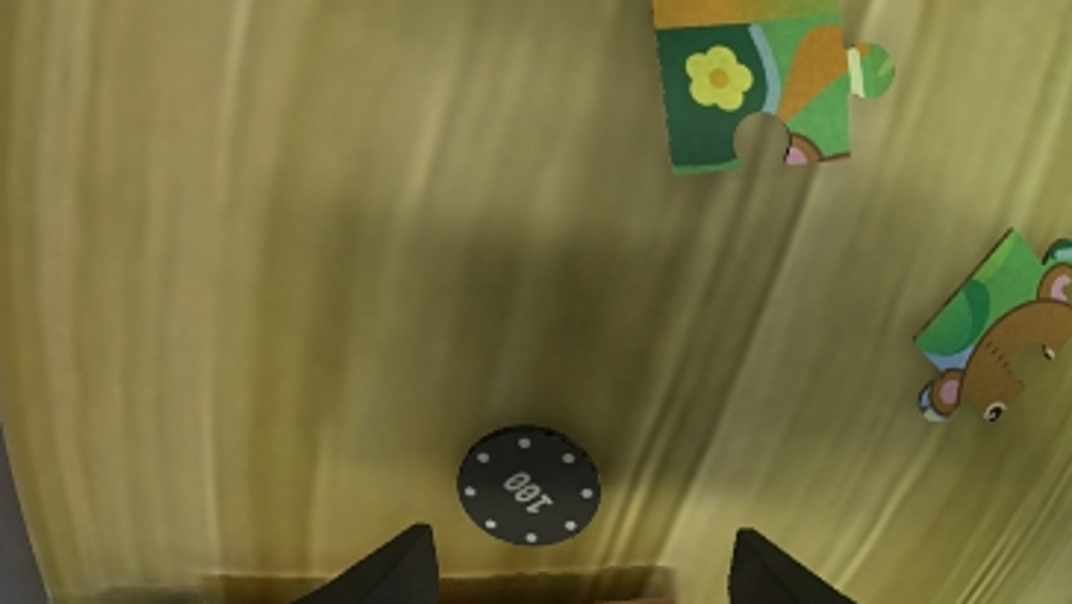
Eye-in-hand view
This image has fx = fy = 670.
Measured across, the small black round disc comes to 0.039 m.
